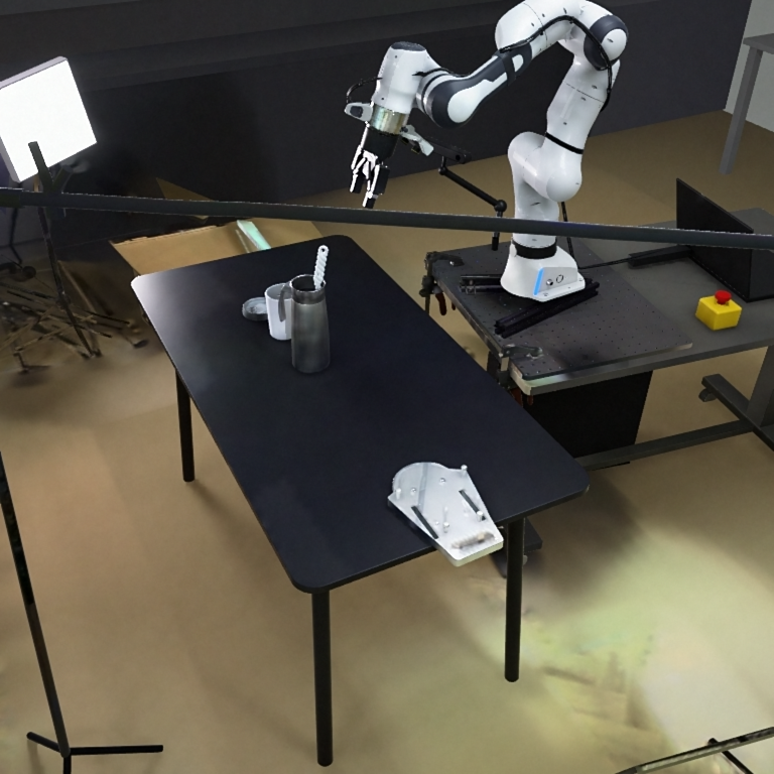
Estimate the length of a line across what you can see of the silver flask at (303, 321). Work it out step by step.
True size ≈ 23.9 cm
Edge pixels: (300, 276), (307, 372)
Size in pixels = √((307 - 300)² + (372 - 276)²) = 96 px
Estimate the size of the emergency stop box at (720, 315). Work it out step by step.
True size ≈ 10.1 cm
Edge pixels: (706, 297), (730, 327)
Size in pixels = √((730 - 706)² + (327 - 297)²) = 38 px
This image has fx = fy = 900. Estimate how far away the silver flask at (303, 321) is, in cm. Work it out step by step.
Distance from the camera = focal length × true size / size in pixels = 900 × 23.9 / 96 = 224.1 cm
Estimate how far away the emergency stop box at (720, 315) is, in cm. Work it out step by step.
Distance from the camera = focal length × true size / size in pixels = 900 × 10.1 / 38 = 239.2 cm
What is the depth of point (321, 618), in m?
1.921
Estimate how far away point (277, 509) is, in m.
1.852
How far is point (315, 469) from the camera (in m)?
1.952
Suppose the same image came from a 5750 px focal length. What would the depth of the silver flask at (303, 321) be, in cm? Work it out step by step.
Distance from the camera = focal length × true size / size in pixels = 5750 × 23.9 / 96 = 1431.5 cm
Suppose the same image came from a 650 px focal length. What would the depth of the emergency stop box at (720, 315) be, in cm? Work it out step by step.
Distance from the camera = focal length × true size / size in pixels = 650 × 10.1 / 38 = 172.8 cm
